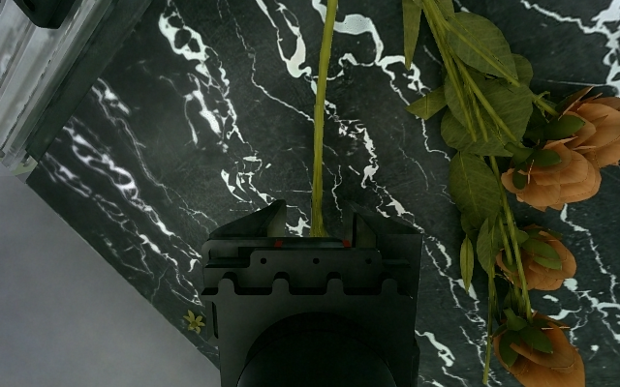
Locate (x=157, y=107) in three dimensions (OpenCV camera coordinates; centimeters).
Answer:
(-13.4, -7.5, 24.3)

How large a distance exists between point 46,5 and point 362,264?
0.303 meters

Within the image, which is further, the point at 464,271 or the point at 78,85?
the point at 78,85

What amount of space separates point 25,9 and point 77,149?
120 millimetres

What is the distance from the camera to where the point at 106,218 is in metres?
0.314

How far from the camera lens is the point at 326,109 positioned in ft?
0.695

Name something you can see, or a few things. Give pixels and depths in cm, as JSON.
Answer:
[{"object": "orange flowers", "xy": [582, 146], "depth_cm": 14.7}]

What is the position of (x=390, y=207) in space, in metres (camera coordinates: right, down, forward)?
(0.068, 0.012, 0.233)

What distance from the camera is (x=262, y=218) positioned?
14.6 cm

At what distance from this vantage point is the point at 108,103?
0.251m

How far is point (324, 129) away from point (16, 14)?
0.288 meters

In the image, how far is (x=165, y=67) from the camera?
0.226m

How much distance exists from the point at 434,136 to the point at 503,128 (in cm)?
4.4

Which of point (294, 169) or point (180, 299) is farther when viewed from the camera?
point (180, 299)

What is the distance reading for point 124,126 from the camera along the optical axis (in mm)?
258

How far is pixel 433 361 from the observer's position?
0.294 m

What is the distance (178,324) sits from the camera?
36.7cm

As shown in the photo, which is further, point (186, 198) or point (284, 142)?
point (186, 198)
